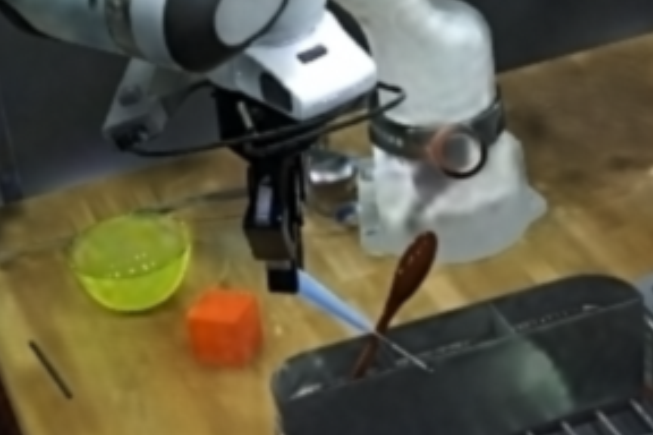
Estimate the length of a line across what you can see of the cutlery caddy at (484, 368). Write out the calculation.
Real size ≈ 30.0 cm
Opposite edges: (281, 429), (643, 322)
Size in pixels = √((643 - 281)² + (429 - 322)²) = 377 px
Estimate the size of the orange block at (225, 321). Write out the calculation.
Real size ≈ 6.9 cm
Opposite edges: (220, 364), (229, 290)
Size in pixels = √((229 - 220)² + (364 - 290)²) = 75 px
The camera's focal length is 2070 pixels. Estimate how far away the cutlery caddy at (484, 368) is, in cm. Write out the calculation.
Distance from the camera = focal length × real size / size in pixels = 2070 × 30.0 / 377 = 164.7 cm
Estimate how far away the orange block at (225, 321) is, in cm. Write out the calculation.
Distance from the camera = focal length × real size / size in pixels = 2070 × 6.9 / 75 = 190.4 cm
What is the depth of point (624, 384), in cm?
164.5
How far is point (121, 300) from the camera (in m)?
1.984
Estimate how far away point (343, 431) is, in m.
1.596
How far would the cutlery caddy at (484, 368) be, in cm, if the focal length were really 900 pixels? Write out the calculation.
Distance from the camera = focal length × real size / size in pixels = 900 × 30.0 / 377 = 71.6 cm
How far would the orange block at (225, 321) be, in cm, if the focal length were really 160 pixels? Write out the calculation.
Distance from the camera = focal length × real size / size in pixels = 160 × 6.9 / 75 = 14.7 cm
